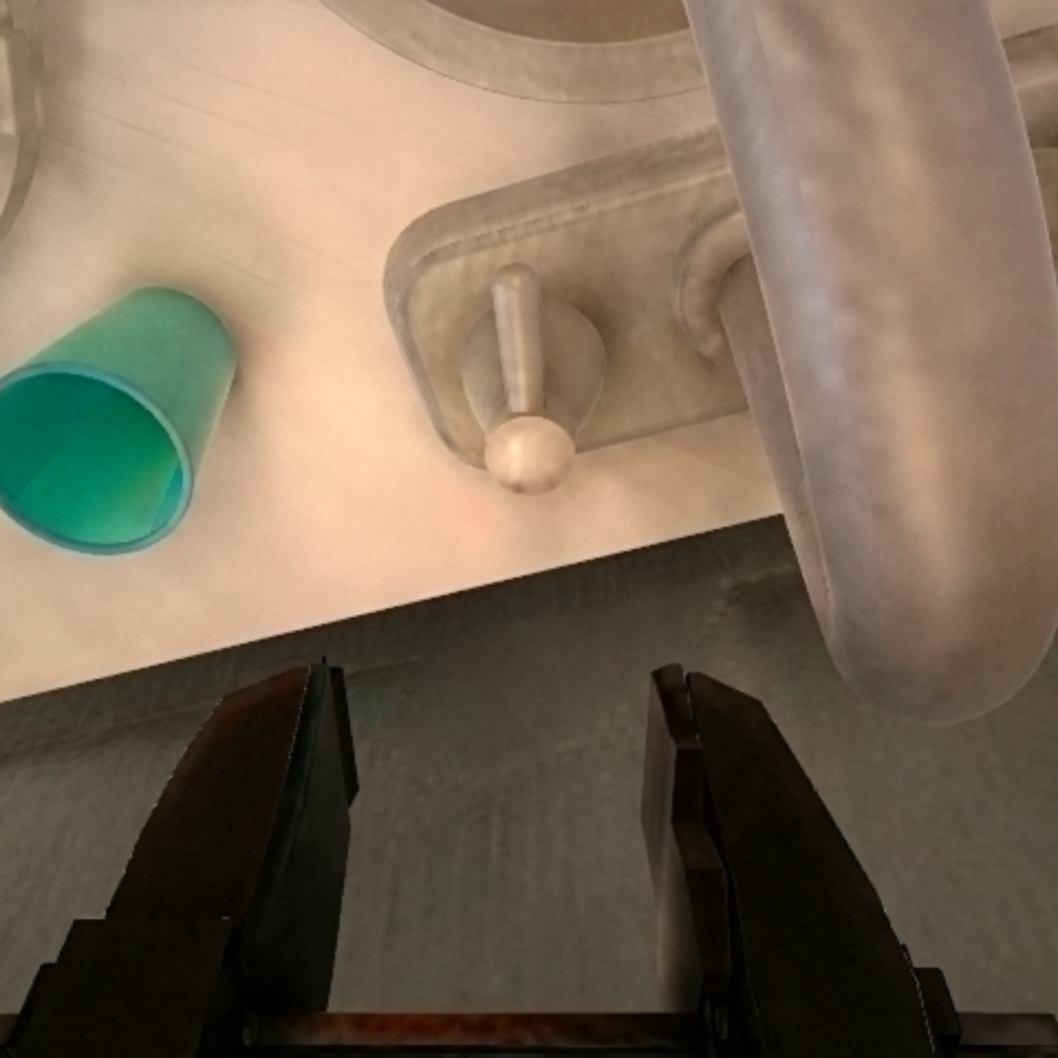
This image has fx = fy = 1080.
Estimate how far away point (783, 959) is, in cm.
8.9
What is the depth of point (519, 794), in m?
0.293
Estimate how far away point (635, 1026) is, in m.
0.092
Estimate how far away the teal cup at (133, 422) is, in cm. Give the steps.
Actual span ≈ 5.9 cm
Endpoints: (3, 511), (235, 353)
Apparent span = √((235 − 3)² + (511 − 353)²) = 281 px
Distance = focal length × actual span / apparent span = 1080 × 5.9 / 281 = 22.7 cm
